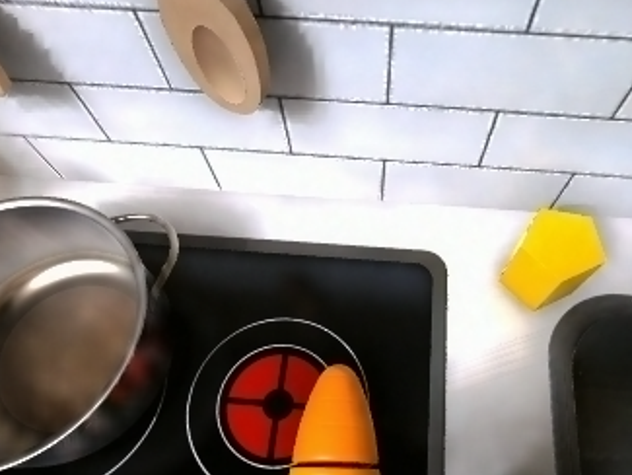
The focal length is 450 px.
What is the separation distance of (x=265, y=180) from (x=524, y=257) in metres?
0.151

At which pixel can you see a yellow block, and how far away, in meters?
(535,259), 0.200 meters

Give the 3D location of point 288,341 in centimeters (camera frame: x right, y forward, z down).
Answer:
(-1.3, 23.1, 5.7)

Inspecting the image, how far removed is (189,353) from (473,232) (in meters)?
0.171

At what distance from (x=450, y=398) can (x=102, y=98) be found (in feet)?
0.732

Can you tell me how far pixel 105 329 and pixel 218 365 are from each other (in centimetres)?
6.5

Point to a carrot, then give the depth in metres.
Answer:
[335,394], 0.182 metres

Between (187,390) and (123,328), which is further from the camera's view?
(123,328)

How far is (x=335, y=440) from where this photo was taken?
0.168 m

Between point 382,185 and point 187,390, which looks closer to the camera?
point 187,390

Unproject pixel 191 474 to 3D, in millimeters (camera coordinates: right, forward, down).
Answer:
(-58, 203, 114)

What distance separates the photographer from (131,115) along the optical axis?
24.6 centimetres

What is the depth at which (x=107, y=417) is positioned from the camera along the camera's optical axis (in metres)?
0.188

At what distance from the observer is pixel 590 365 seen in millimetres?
256

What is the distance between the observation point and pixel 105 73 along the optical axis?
22.5 cm

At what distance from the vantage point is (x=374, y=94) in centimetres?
20.7

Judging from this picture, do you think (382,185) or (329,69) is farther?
(382,185)

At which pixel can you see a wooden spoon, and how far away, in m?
(210,20), 0.163 m

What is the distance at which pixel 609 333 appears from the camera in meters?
0.232

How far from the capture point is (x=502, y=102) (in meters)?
0.197
